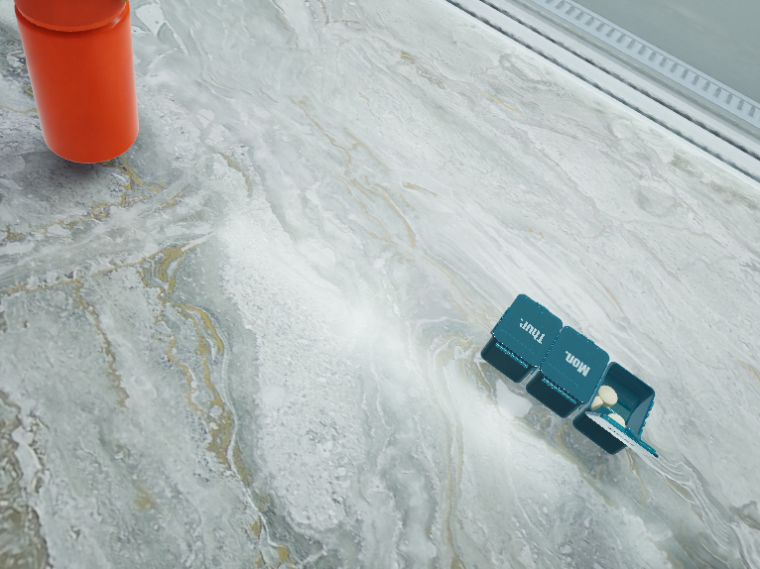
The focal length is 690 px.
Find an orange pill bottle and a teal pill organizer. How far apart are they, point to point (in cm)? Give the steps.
Orange pill bottle: at (84, 130), depth ≈ 36.1 cm
Teal pill organizer: at (560, 361), depth ≈ 36.0 cm
Difference in the image plane ≈ 27.6 cm
Depth difference = 36.1 - 36.0 = 0.1 cm
Distance = √(difference in the image plane² + depth difference²) = √(27.6² + 0.1²) = 27.6 cm
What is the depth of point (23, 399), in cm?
30.9
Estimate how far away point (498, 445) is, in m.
0.35
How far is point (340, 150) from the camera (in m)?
0.46
